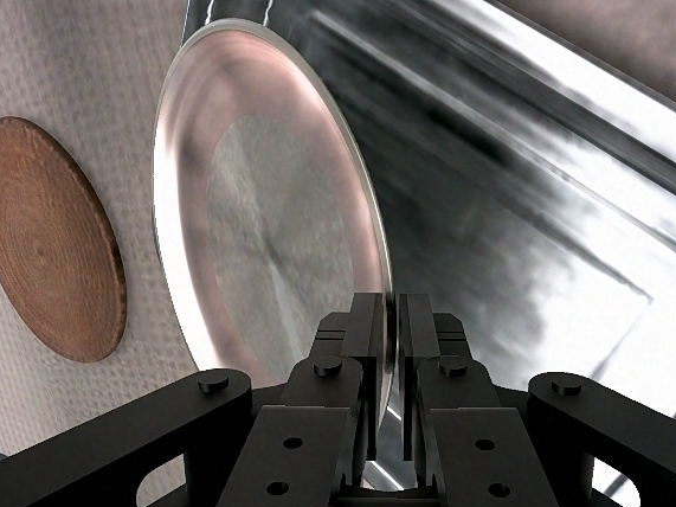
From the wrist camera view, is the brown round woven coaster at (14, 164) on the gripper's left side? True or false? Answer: True.
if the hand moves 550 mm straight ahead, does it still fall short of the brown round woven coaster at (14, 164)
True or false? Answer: False.
